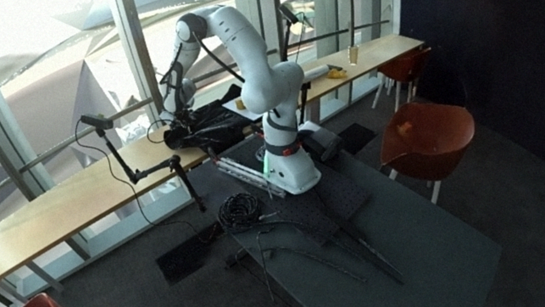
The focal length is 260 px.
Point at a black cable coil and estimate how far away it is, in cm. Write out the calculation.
Position in the image: (244, 197)
Opposite edges: (220, 223), (259, 203)
Size in the image = √((259 - 220)² + (223 - 203)²) = 44 px
True size ≈ 15.4 cm
Depth = focal length × true size / size in the image = 260 × 15.4 / 44 = 91.0 cm
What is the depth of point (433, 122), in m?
1.469
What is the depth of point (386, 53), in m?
2.077
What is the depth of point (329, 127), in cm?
252.1
